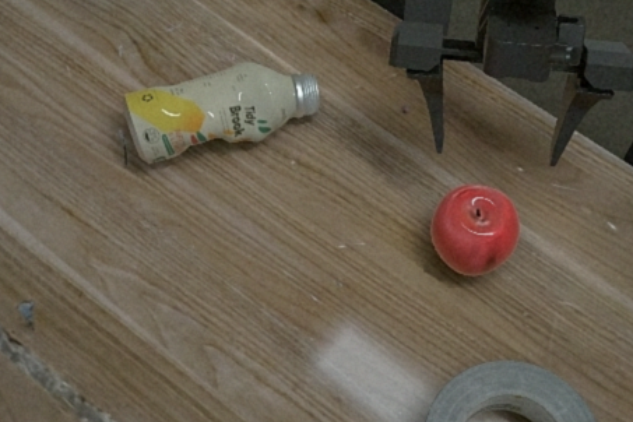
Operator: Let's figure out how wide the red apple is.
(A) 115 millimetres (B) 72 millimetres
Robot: (B)
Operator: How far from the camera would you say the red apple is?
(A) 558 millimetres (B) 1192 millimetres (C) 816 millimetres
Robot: (C)
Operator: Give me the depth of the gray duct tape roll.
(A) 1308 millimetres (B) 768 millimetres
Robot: (B)
